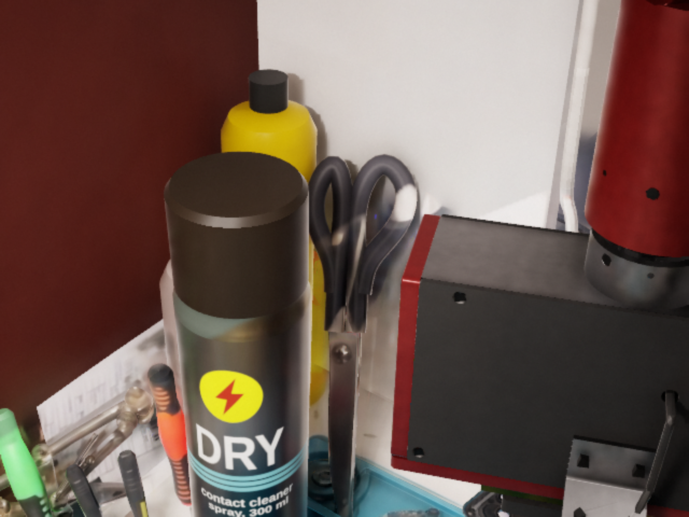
- How far is the spray can @ [231, 424] away from the dark grey tool handle @ [89, 504]? In cm, please.
- Approximately 9.6cm.
- What is the direct line distance between the large scissors @ [359, 267] and pixel [644, 112]? In cm, please.
- Just about 26.0cm.
- The large scissors @ [359, 267] vs pixel [287, 333]: is the first one farther from the camera?
- yes
- Camera-to-dark grey tool handle @ [89, 504] range? In cm, please.
- Close to 45.6cm.
- Measure pixel [93, 438] to pixel [628, 151], straight line. In cm, please.
- Looks like 29.4cm.
- If I'm looking through this camera, how far away is the spray can @ [231, 424]? In cm, please.
- The depth is 40.6cm.
- How far away from the viewer does pixel [100, 485] sit? In cm, please.
- Somewhere near 48.3cm.
- Determine whether pixel [644, 112] is located at a distance greater than 10cm from the camera.
- yes
